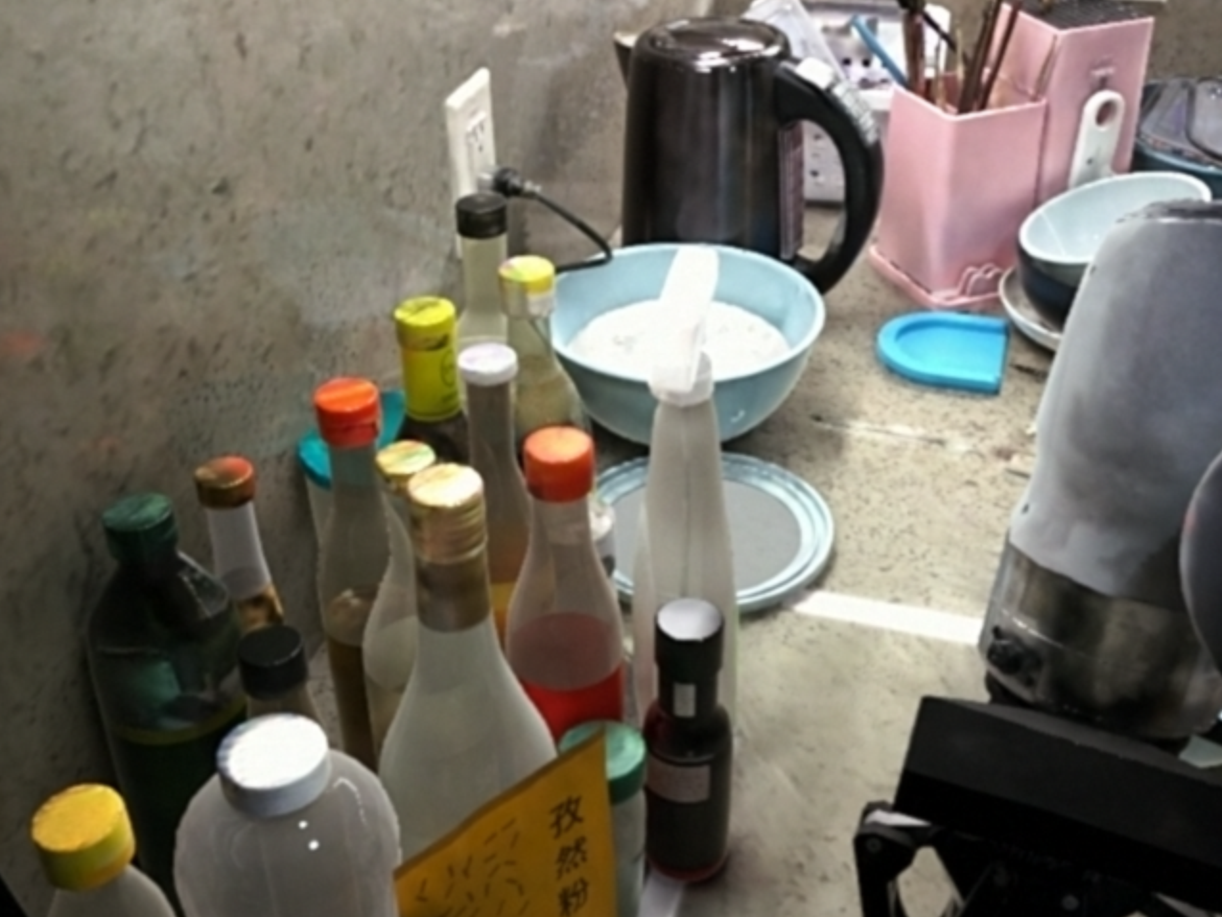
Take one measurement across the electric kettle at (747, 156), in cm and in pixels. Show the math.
Real size: about 20.7 cm
Opposite edges: (623, 160), (884, 152)
Size in the image = sqrt((884 - 623)^2 + (160 - 152)^2) = 261 px
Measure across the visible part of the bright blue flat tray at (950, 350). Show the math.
Real size: about 10.2 cm
Opposite edges: (879, 341), (1003, 357)
Size in the image = sqrt((1003 - 879)^2 + (357 - 341)^2) = 125 px
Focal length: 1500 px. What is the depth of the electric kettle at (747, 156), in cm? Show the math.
Distance = focal length * real size / size in the image = 1500 * 20.7 / 261 = 119.0 cm
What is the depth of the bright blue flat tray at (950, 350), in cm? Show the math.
Distance = focal length * real size / size in the image = 1500 * 10.2 / 125 = 122.4 cm
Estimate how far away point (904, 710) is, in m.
0.882
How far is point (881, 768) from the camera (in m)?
0.843
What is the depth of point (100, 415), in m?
0.674
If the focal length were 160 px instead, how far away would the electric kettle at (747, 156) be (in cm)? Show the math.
Distance = focal length * real size / size in the image = 160 * 20.7 / 261 = 12.7 cm
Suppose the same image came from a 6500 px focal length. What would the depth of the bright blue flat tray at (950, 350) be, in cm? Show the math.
Distance = focal length * real size / size in the image = 6500 * 10.2 / 125 = 530.4 cm
